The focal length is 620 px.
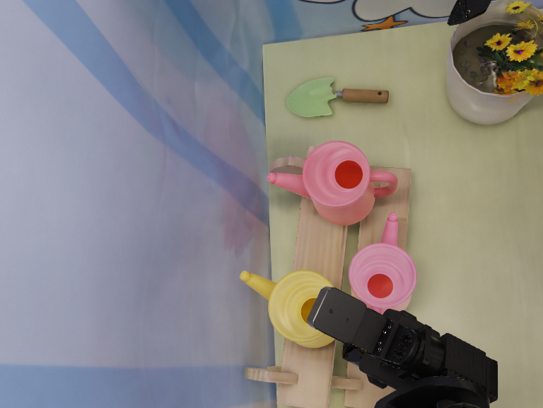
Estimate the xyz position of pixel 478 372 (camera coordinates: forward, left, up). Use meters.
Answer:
(0.579, -0.193, -0.157)

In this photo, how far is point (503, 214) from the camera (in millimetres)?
1063

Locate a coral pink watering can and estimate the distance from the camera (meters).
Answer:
(338,192), 0.859 meters

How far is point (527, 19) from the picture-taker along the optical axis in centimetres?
101.1

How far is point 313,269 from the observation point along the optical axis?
95.3 centimetres

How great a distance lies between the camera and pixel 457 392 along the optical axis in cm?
55.3

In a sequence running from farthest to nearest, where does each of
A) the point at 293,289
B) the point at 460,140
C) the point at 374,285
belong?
the point at 460,140, the point at 374,285, the point at 293,289

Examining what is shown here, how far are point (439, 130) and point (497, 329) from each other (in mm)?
359

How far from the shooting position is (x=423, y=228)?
42.49 inches

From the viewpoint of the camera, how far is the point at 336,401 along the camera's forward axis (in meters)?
1.028

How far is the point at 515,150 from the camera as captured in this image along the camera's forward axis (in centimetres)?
108.8

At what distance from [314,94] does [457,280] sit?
16.96 inches

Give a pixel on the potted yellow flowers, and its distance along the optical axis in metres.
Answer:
(493, 85), 1.027 metres

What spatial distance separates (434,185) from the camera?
1.096m

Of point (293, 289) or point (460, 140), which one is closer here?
point (293, 289)

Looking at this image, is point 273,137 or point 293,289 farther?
point 273,137

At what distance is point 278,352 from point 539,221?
0.495 m

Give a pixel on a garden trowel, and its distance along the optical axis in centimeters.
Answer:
(317, 89), 117.5 centimeters

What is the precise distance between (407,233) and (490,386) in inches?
20.35

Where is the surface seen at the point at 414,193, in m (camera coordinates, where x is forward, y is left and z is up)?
(1.098, -0.255, 0.018)
